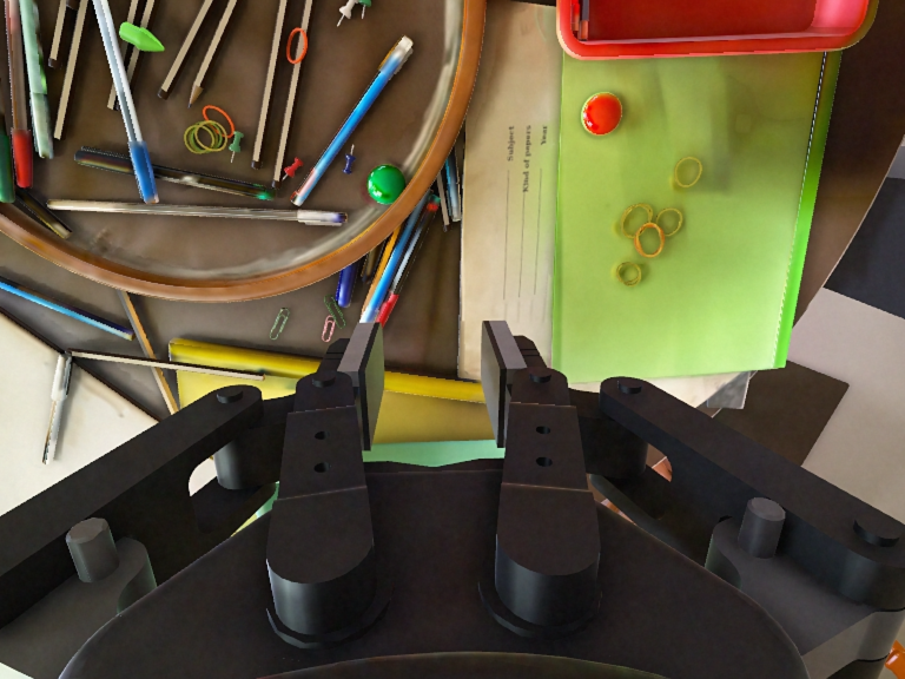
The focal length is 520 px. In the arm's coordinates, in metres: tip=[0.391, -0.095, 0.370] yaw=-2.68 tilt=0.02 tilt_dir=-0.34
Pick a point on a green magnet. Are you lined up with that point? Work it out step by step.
Green magnet: pixel (388, 186)
Spot straight below the gripper: (434, 215)
Offset right in the picture ≈ -0.035 m
Offset up in the picture ≈ 0.025 m
Picture right, in the arm's axes = (cos(yaw), sin(yaw)) = (cos(-2.68), sin(-2.68)) = (-0.895, -0.445)
Picture up, in the arm's axes = (-sin(yaw), cos(yaw)) = (0.445, -0.895)
Move = offset right * picture right + offset up * picture up = -0.035 * (-0.895, -0.445) + 0.025 * (0.445, -0.895) = (0.042, -0.007) m
New position = tip + move = (0.391, -0.095) + (0.042, -0.007) = (0.433, -0.102) m
Length of the move = sqrt(0.042^2 + (-0.007)^2) = 0.043 m
Lined up (within 0.02 m)? 0.043 >= 0.02, so no
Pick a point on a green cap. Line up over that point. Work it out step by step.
Green cap: pixel (150, 44)
Spot straight below the gripper: (434, 215)
Offset right in the picture ≈ -0.192 m
Offset up in the picture ≈ 0.121 m
Picture right, in the arm's axes = (cos(yaw), sin(yaw)) = (cos(-2.68), sin(-2.68)) = (-0.895, -0.445)
Picture up, in the arm's axes = (-sin(yaw), cos(yaw)) = (0.445, -0.895)
Move = offset right * picture right + offset up * picture up = -0.192 * (-0.895, -0.445) + 0.121 * (0.445, -0.895) = (0.226, -0.023) m
New position = tip + move = (0.391, -0.095) + (0.226, -0.023) = (0.617, -0.118) m
Length of the move = sqrt(0.226^2 + (-0.023)^2) = 0.227 m
Lined up to begin with (within 0.02 m)? 0.227 >= 0.02, so no
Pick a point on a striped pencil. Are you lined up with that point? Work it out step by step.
Striped pencil: pixel (172, 76)
Spot straight below the gripper: (434, 215)
Offset right in the picture ≈ -0.186 m
Offset up in the picture ≈ 0.102 m
Picture right, in the arm's axes = (cos(yaw), sin(yaw)) = (cos(-2.68), sin(-2.68)) = (-0.895, -0.445)
Picture up, in the arm's axes = (-sin(yaw), cos(yaw)) = (0.445, -0.895)
Move = offset right * picture right + offset up * picture up = -0.186 * (-0.895, -0.445) + 0.102 * (0.445, -0.895) = (0.212, -0.009) m
New position = tip + move = (0.391, -0.095) + (0.212, -0.009) = (0.603, -0.104) m
Length of the move = sqrt(0.212^2 + (-0.009)^2) = 0.212 m
Lined up (within 0.02 m)? 0.212 >= 0.02, so no
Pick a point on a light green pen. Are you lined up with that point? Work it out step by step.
Light green pen: pixel (34, 48)
Spot straight below the gripper: (434, 215)
Offset right in the picture ≈ -0.277 m
Offset up in the picture ≈ 0.119 m
Picture right, in the arm's axes = (cos(yaw), sin(yaw)) = (cos(-2.68), sin(-2.68)) = (-0.895, -0.445)
Picture up, in the arm's axes = (-sin(yaw), cos(yaw)) = (0.445, -0.895)
Move = offset right * picture right + offset up * picture up = -0.277 * (-0.895, -0.445) + 0.119 * (0.445, -0.895) = (0.301, 0.017) m
New position = tip + move = (0.391, -0.095) + (0.301, 0.017) = (0.692, -0.078) m
Length of the move = sqrt(0.301^2 + 0.017^2) = 0.301 m
Lined up (within 0.02 m)? 0.301 >= 0.02, so no
